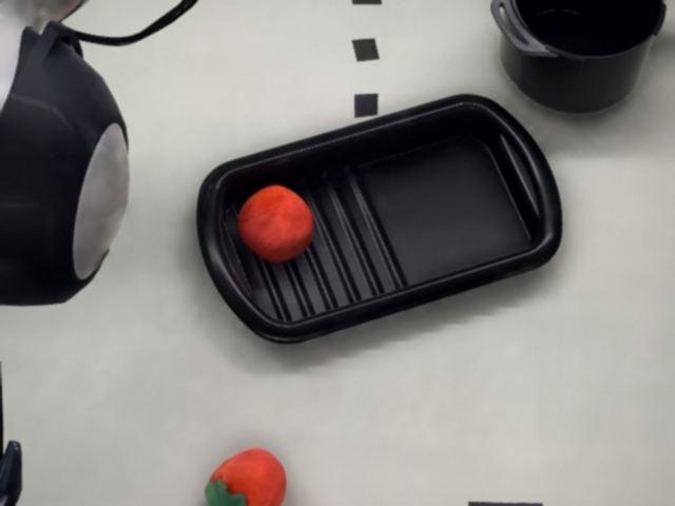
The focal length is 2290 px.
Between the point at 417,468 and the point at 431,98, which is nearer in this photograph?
the point at 417,468

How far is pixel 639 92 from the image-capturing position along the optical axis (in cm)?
172.7

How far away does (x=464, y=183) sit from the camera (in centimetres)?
167.9

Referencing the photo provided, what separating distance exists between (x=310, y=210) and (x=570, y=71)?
21.3 cm

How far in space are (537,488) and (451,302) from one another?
15.4 cm

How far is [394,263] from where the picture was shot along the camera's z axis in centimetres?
164.3

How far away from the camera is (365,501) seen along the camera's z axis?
5.100ft

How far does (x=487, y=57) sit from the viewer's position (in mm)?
1738

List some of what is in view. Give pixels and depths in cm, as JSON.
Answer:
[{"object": "black baking tray", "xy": [459, 185], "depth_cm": 167.8}, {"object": "toy fruit", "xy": [275, 228], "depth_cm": 160.2}]

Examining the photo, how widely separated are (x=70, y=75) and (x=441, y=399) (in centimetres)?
68.0

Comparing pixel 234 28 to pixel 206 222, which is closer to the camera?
pixel 206 222

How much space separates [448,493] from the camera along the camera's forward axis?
1.559 metres

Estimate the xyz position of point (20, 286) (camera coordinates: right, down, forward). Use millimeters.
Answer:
(-132, 14, 957)

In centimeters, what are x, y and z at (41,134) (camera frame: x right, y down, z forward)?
(-12.1, -4.9, 94.0)

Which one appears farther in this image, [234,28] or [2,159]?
[234,28]

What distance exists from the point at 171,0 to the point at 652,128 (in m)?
0.378

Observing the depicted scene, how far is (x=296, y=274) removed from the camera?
1.635 m

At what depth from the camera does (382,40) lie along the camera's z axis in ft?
5.715
